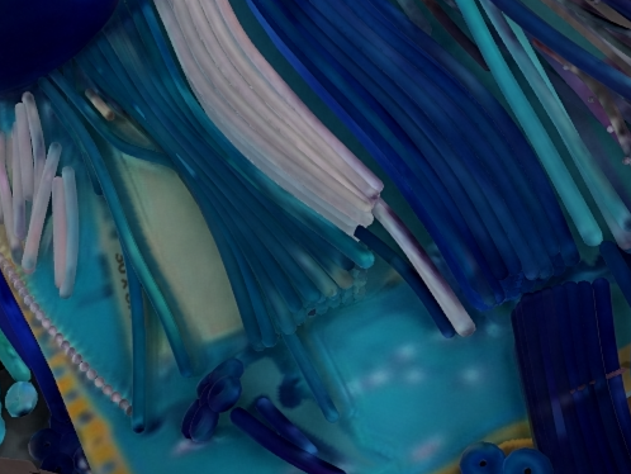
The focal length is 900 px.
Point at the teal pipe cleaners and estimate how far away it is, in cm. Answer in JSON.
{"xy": [286, 260], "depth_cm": 34.3}
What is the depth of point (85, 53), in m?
0.438
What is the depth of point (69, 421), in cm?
36.3
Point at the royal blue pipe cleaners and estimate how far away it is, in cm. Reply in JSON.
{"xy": [382, 79], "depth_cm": 37.6}
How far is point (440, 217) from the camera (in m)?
0.341
